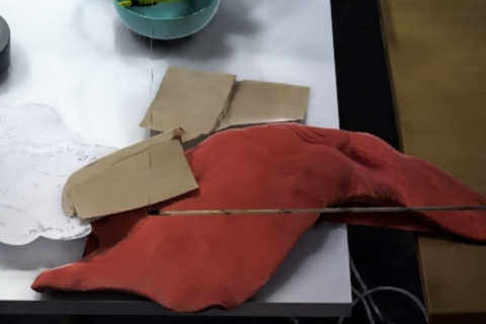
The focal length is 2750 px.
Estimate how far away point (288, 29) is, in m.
4.094
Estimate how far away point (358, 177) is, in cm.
375.6
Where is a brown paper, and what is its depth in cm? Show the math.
Location: (97, 187)
Opposite edges: (61, 205), (186, 158)
Size in pixels = √((186 − 61)² + (205 − 158)²) = 134 px
Real size ≈ 18.2 cm
Distance = focal length × real size / size in pixels = 2750 × 18.2 / 134 = 373.5 cm
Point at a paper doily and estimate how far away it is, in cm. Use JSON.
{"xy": [6, 212], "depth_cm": 374.8}
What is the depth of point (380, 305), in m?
4.673
